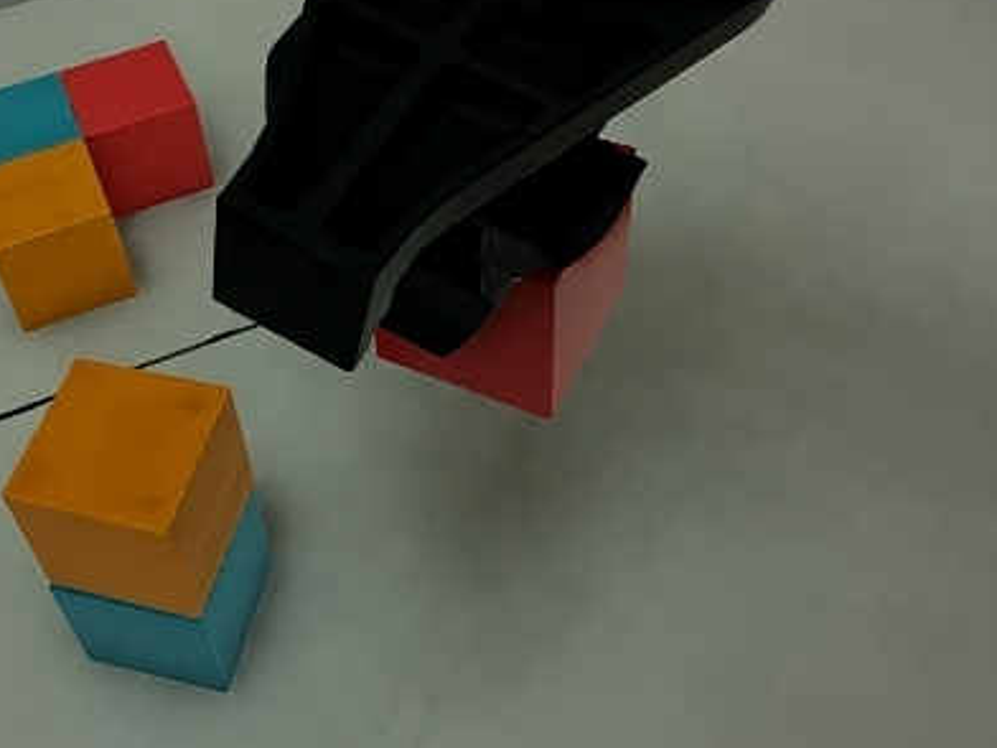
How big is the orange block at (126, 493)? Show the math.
Actual size ≈ 5.5 cm
Edge pixels: (102, 594), (155, 374)
Size in pixels = √((155 − 102)² + (594 − 374)²) = 226 px
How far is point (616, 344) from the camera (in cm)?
37.3
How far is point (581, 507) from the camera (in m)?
0.337
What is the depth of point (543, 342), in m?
0.220
